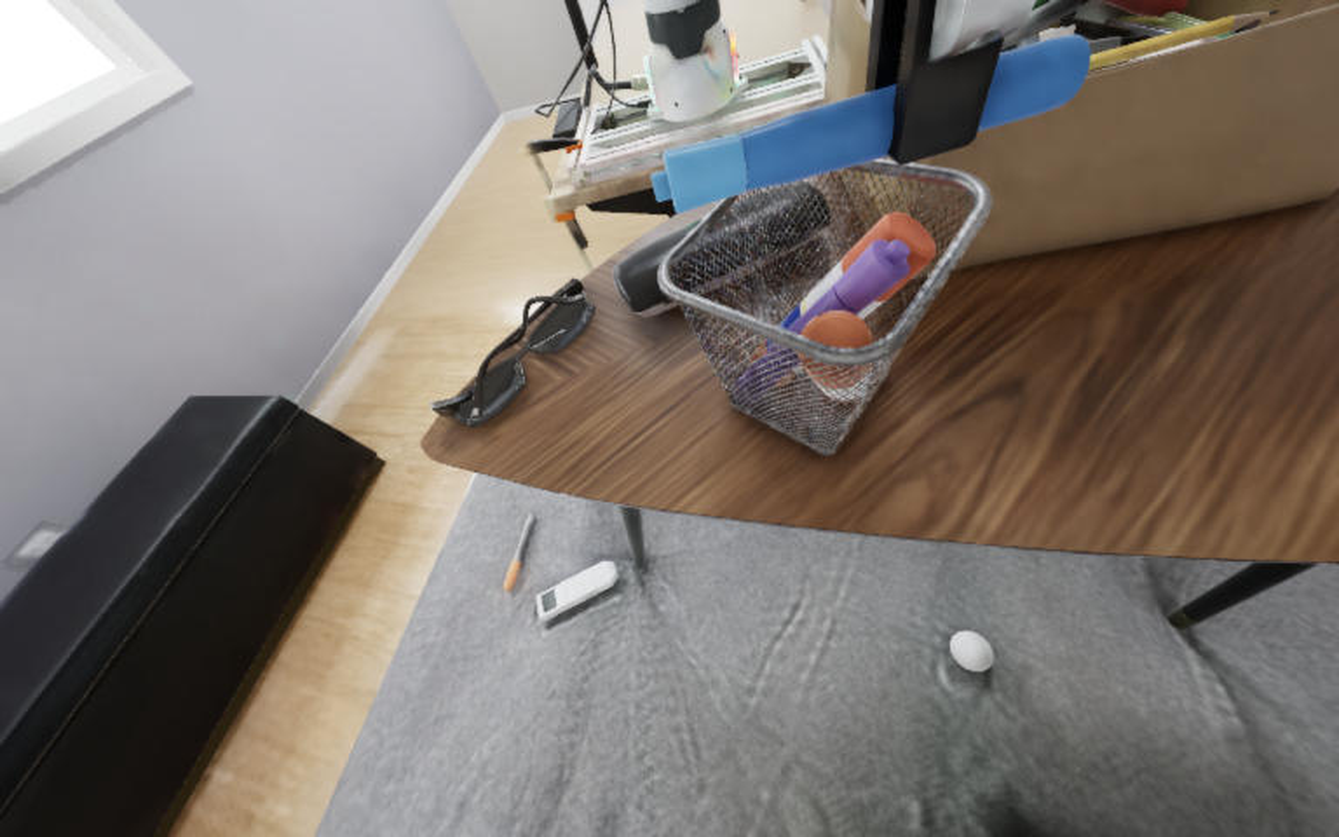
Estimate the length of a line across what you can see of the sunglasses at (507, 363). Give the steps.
Actual span ≈ 13.7 cm
Endpoints: (455, 417), (583, 288)
Span in the image = √((583 − 455)² + (417 − 288)²) = 182 px
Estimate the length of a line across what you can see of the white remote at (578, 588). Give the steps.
Actual span ≈ 14.1 cm
Endpoints: (537, 609), (616, 569)
Span in the image = √((616 − 537)² + (609 − 569)²) = 89 px
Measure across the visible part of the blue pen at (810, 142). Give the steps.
Actual span ≈ 4.1 cm
Endpoints: (746, 161), (894, 119)
Span in the image = √((894 − 746)² + (161 − 119)²) = 154 px
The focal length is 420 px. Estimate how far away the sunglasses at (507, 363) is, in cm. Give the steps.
Depth = focal length × actual span ÷ span in the image = 420 × 13.7 ÷ 182 = 31.6 cm
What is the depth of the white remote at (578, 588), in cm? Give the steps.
Depth = focal length × actual span ÷ span in the image = 420 × 14.1 ÷ 89 = 66.5 cm
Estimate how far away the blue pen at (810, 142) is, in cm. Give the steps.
Depth = focal length × actual span ÷ span in the image = 420 × 4.1 ÷ 154 = 11.2 cm
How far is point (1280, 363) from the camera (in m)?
0.197
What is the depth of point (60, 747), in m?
0.886
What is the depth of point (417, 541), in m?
1.356
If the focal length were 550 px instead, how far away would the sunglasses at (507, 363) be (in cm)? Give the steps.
Depth = focal length × actual span ÷ span in the image = 550 × 13.7 ÷ 182 = 41.4 cm
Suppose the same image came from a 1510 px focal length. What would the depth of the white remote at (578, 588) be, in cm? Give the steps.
Depth = focal length × actual span ÷ span in the image = 1510 × 14.1 ÷ 89 = 239.2 cm
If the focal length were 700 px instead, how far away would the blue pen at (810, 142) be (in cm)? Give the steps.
Depth = focal length × actual span ÷ span in the image = 700 × 4.1 ÷ 154 = 18.6 cm
